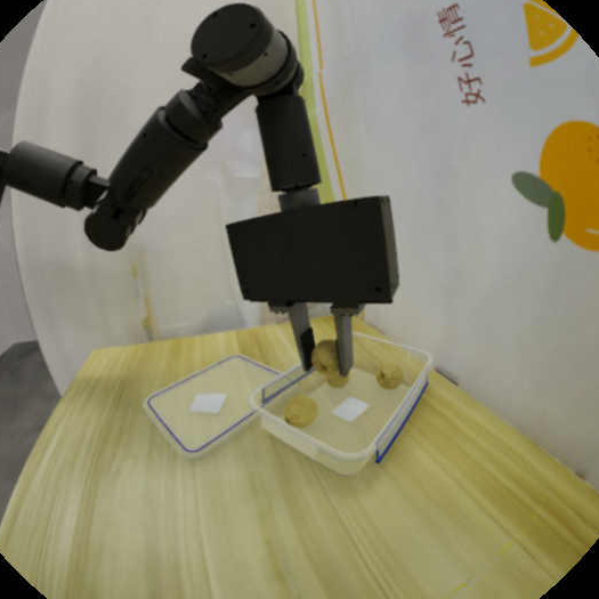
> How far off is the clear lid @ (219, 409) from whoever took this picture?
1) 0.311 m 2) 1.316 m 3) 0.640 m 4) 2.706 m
1)
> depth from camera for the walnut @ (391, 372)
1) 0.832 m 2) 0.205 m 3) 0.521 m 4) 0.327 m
4)
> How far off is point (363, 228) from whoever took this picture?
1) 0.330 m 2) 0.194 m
2)
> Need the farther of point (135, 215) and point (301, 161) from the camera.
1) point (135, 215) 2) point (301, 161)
1)
